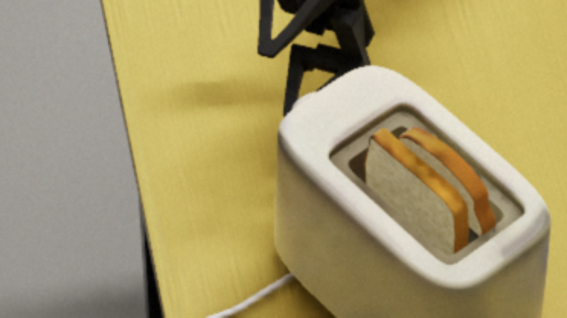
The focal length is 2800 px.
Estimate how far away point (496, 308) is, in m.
2.20
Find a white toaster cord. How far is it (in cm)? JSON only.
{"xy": [269, 288], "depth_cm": 234.1}
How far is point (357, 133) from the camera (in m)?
2.25
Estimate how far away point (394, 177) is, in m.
2.21
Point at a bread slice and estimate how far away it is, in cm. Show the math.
Pixel: (438, 157)
Edge pixels: (413, 126), (493, 226)
Span in the image = sqrt((493 - 413)^2 + (226 - 126)^2) = 128 px
True span ≈ 10.1 cm
Distance = focal length * true span / span in the image = 2800 * 10.1 / 128 = 220.9 cm
